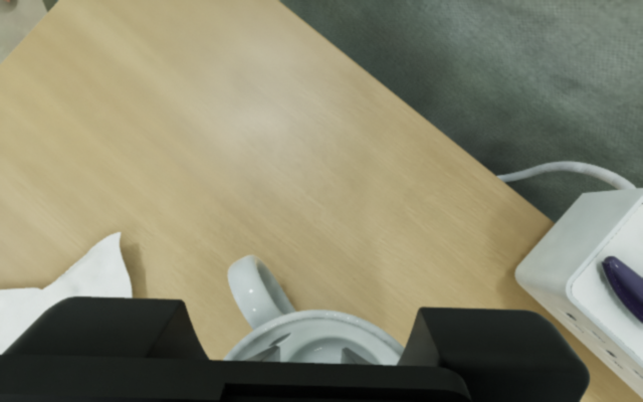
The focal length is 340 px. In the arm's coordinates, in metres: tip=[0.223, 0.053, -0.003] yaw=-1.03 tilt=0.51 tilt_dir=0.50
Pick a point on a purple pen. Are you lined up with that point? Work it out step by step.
Purple pen: at (618, 275)
Spot straight below the gripper: (311, 332)
Error right in the picture: about 0.140 m
Error up in the picture: about 0.041 m
Picture right, in the arm's axes = (cos(yaw), sin(yaw)) = (cos(-1.03), sin(-1.03)) = (0.515, -0.857)
Picture up, in the arm's axes = (-sin(yaw), cos(yaw)) = (0.857, 0.515)
Move = error right * picture right + error up * picture up = 0.140 * (0.515, -0.857) + 0.041 * (0.857, 0.515) = (0.107, -0.099) m
Target = tip + move = (0.223, 0.053) + (0.107, -0.099) = (0.330, -0.046) m
Length of the move = sqrt(0.107^2 + (-0.099)^2) = 0.146 m
Lined up (within 0.02 m)? 0.146 >= 0.02, so no
